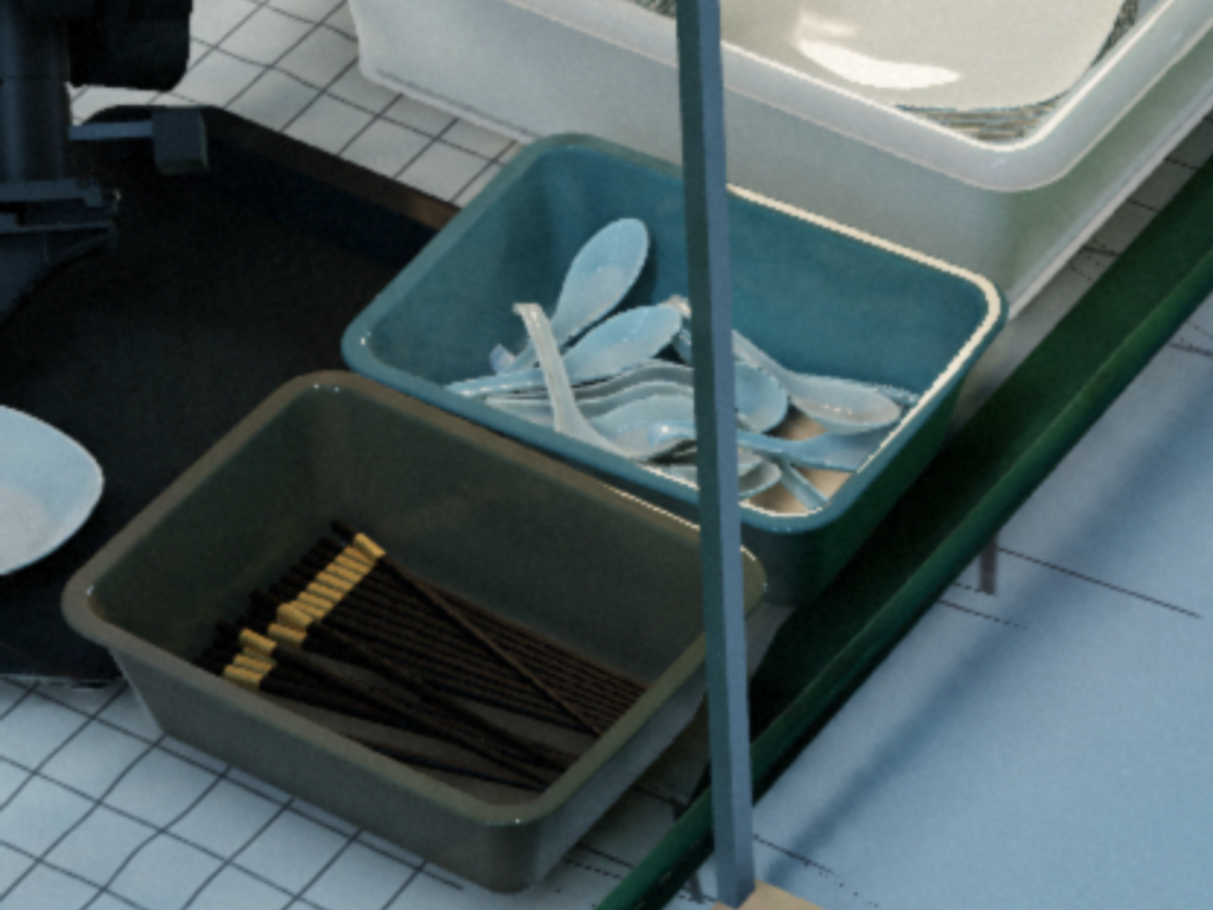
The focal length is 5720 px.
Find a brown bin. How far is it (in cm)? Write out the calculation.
Location: (132, 596)
Edges: (157, 497), (667, 744)
Apparent span = sqrt((667 - 157)^2 + (744 - 497)^2) = 567 px
Real span ≈ 29.4 cm
Distance from the camera = focal length * real span / apparent span = 5720 * 29.4 / 567 = 296.6 cm
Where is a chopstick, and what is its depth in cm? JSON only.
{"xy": [441, 608], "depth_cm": 296.8}
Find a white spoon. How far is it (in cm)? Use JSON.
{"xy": [607, 345], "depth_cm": 310.6}
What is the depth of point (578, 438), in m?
3.04
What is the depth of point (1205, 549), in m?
3.02
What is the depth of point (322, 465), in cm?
300.2
